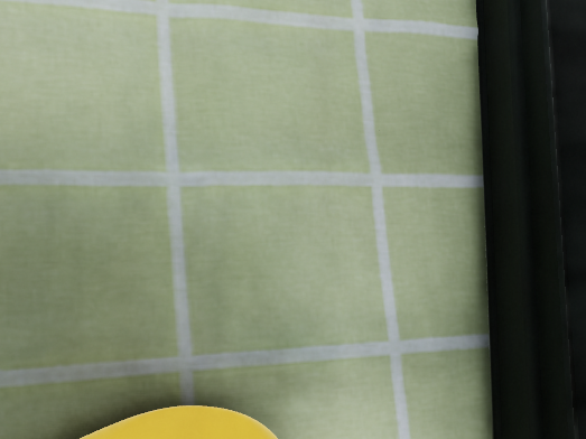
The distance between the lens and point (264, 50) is 139 millimeters.
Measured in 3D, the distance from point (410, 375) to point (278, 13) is 90 millimeters.
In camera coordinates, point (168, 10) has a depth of 134 millimeters.
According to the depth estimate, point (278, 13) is 142 millimeters from the camera.
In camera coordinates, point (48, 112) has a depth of 119 millimeters.
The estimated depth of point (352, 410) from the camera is 122 millimeters.
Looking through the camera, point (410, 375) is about 128 millimeters away.
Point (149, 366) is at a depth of 111 millimeters.
